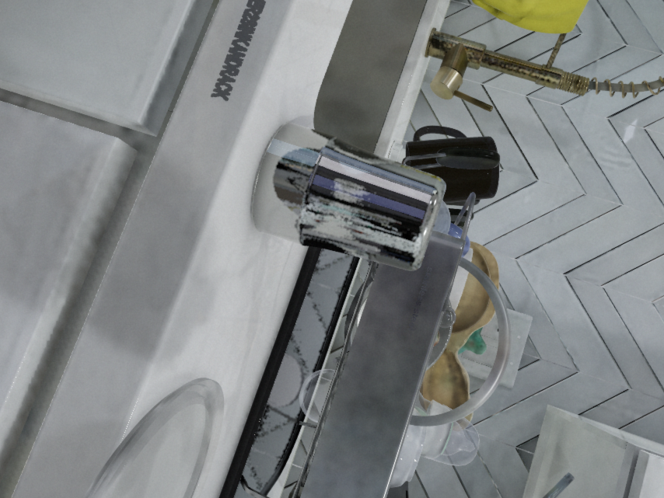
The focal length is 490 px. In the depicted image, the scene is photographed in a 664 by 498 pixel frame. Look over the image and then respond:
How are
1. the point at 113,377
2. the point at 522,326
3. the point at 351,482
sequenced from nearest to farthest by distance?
1. the point at 113,377
2. the point at 351,482
3. the point at 522,326

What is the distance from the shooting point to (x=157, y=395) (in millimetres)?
234

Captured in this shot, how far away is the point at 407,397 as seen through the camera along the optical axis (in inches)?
15.09

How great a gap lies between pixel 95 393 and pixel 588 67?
0.95m

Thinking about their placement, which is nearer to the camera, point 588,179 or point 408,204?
point 408,204

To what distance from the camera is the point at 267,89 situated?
24.2cm

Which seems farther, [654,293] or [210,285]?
[654,293]

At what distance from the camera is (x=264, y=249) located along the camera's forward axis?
1.044ft

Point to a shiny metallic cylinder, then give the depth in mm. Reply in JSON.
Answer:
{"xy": [339, 189], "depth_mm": 257}

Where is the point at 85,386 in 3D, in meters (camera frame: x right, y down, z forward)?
(-0.108, 0.061, 0.222)

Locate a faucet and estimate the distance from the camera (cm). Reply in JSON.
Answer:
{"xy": [464, 50], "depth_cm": 78.4}

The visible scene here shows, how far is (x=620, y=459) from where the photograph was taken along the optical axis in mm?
535

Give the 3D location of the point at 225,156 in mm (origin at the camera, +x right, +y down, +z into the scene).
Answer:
(-50, -43, 232)

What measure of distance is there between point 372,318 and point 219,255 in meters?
0.18

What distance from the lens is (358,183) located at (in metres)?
0.26

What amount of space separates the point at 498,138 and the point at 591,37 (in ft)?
0.87

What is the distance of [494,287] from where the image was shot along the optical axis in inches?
16.19

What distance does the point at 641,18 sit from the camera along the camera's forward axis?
2.850 ft

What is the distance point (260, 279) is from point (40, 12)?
192mm

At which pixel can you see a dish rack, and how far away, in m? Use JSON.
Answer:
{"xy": [377, 424], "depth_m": 0.382}
